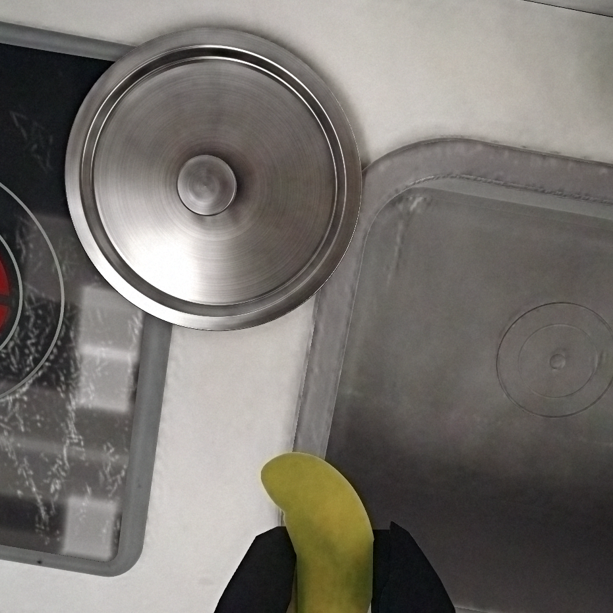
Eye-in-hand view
How far left or right should I steer the arm to line up with the silver pot lid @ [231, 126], in millimetres? Leave out the unit. Use signs: + is right. -> -33
From the wrist camera's point of view, how high or low is the silver pot lid relative to the gripper's aim, in millimetres? Leave out the unit. Positive means down. -> -124
tcp to the silver pot lid along the approach axis, how far
Answer in millimetres. Leave out the unit. -> 41
